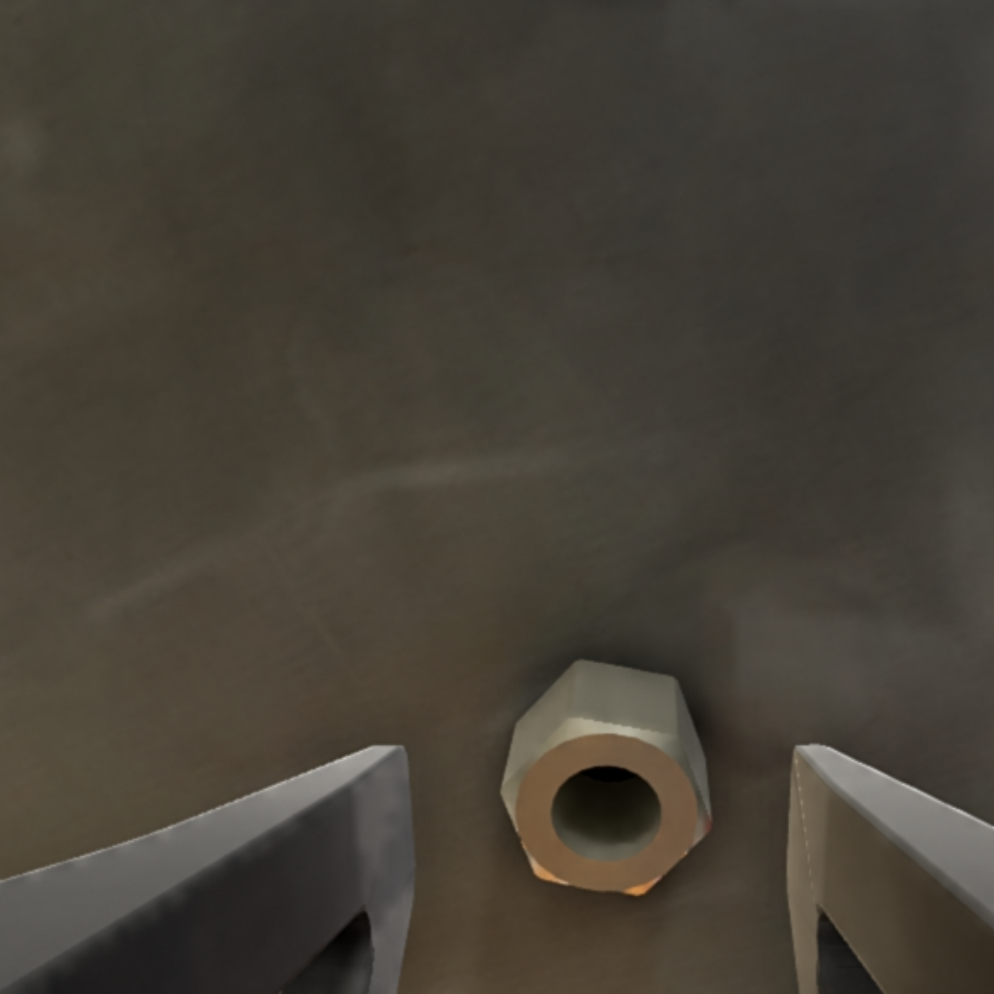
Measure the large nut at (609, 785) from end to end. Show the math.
Real span ≈ 2.1 cm
Opposite edges: (590, 888), (632, 669)
Span in the image = sqrt((632 - 590)^2 + (888 - 669)^2) = 223 px
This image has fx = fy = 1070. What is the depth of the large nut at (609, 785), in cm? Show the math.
Distance from the camera = focal length * real span / span in the image = 1070 * 2.1 / 223 = 10.1 cm
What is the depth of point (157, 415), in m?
0.101
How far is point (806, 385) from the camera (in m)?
0.100
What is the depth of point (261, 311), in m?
0.098
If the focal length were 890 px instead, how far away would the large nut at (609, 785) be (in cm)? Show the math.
Distance from the camera = focal length * real span / span in the image = 890 * 2.1 / 223 = 8.4 cm
